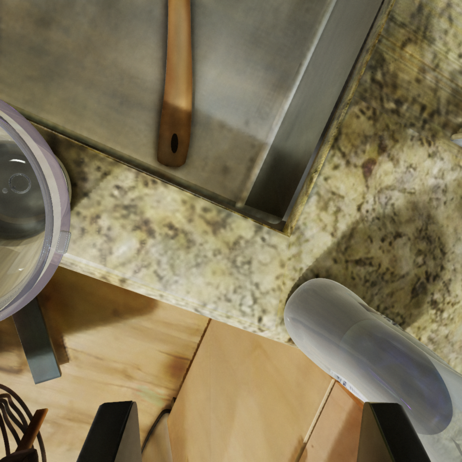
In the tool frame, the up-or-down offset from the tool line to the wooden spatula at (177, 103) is 5.6 centimetres up.
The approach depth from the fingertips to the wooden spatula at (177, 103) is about 40.0 centimetres.
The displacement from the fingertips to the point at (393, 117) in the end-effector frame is 13.8 centimetres right, 4.6 centimetres up and 30.2 centimetres forward.
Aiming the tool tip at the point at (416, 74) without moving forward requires 15.7 centimetres right and 8.2 centimetres up.
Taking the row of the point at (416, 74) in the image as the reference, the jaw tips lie below it.
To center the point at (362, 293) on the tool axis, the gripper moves 11.8 centimetres right and 10.9 centimetres down.
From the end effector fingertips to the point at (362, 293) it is 31.6 centimetres.
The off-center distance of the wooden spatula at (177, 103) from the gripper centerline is 6.2 centimetres left.
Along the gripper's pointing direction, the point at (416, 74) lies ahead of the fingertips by 31.2 centimetres.
